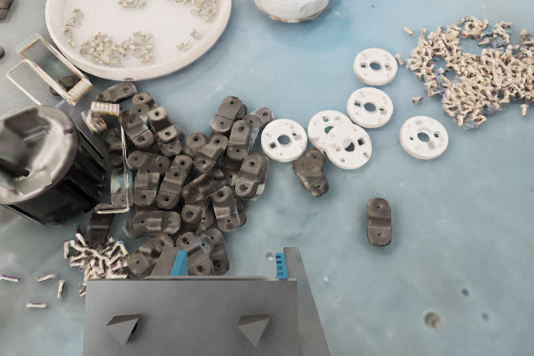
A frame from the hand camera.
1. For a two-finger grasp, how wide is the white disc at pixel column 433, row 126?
~1.0 inches
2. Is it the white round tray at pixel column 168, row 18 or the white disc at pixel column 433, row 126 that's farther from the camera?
the white round tray
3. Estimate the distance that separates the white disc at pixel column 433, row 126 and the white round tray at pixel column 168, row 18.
~6.9 inches
